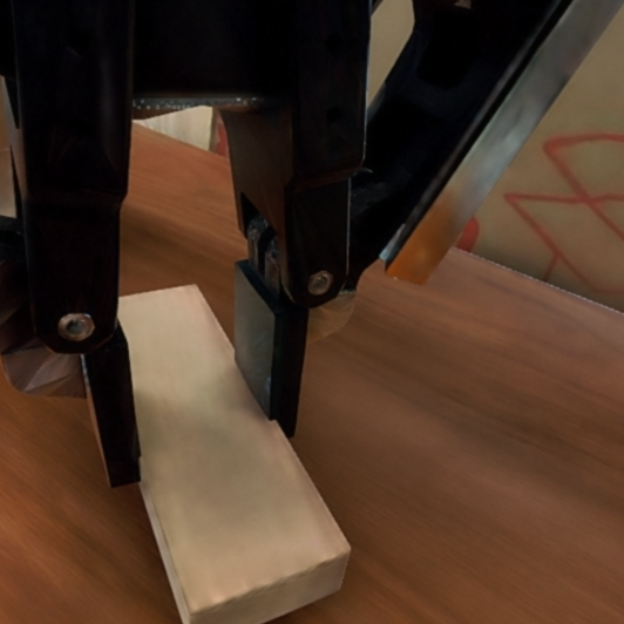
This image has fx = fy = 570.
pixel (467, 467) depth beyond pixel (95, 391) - 5.1 centimeters.
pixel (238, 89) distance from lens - 7.8 centimeters.
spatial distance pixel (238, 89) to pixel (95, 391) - 5.3 centimeters.
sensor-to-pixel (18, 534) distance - 11.8 centimeters.
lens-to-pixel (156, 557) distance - 11.7 centimeters.
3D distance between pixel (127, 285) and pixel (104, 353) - 11.3 centimeters.
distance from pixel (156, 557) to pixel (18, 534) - 3.1 centimeters.
